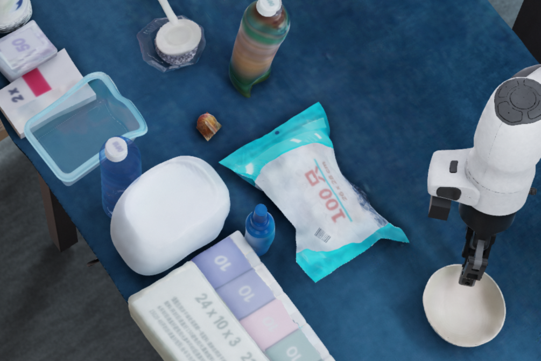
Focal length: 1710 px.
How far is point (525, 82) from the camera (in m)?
2.12
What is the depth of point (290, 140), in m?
2.43
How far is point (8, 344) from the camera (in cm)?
316.9
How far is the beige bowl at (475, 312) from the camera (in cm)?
233.4
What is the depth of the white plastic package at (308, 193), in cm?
251.9
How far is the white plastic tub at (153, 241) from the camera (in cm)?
234.8
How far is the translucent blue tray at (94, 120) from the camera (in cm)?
245.7
